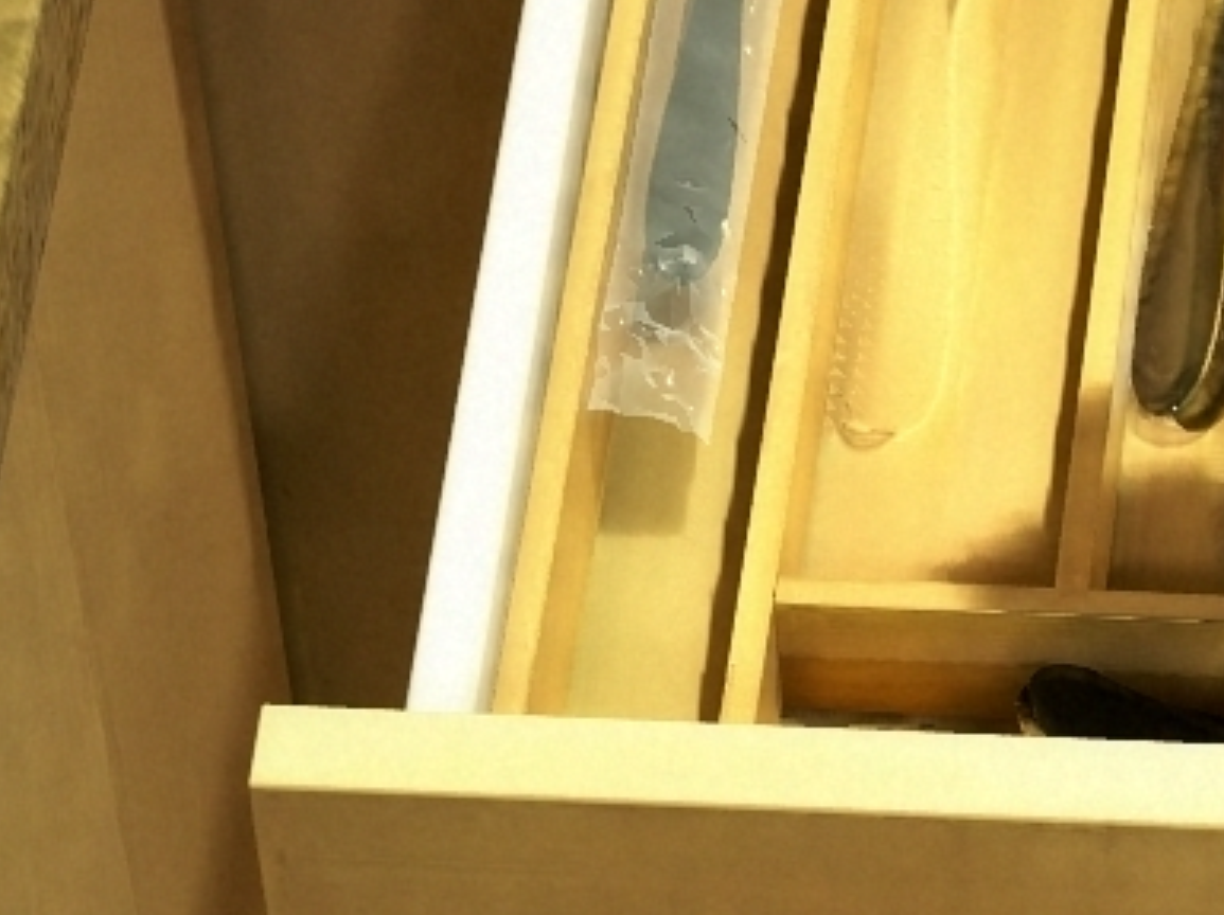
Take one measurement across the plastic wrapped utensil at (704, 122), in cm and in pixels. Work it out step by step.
True span: about 2.4 cm
Edge pixels: (639, 112), (759, 132)
Span in the image = sqrt((759 - 639)^2 + (132 - 112)^2) = 122 px
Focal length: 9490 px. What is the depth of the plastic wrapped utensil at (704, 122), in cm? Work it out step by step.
Distance from the camera = focal length * true span / span in the image = 9490 * 2.4 / 122 = 186.7 cm
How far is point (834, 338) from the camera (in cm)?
184.4
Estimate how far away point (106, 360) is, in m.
2.01
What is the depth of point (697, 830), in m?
1.67
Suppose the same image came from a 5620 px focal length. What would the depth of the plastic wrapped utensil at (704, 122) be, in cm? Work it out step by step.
Distance from the camera = focal length * true span / span in the image = 5620 * 2.4 / 122 = 110.6 cm
